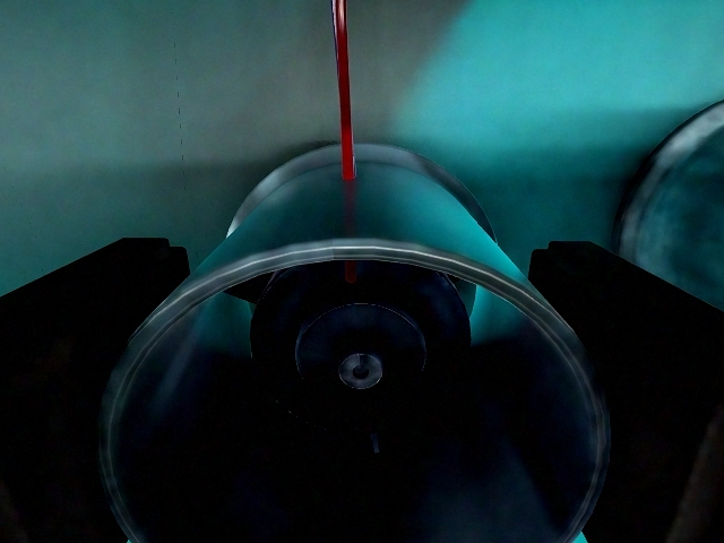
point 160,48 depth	8.4 cm
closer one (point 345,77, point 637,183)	Point 345,77
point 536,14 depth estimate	8.0 cm
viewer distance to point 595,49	8.2 cm
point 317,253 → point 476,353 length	5.7 cm
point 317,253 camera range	3.4 cm
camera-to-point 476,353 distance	8.1 cm
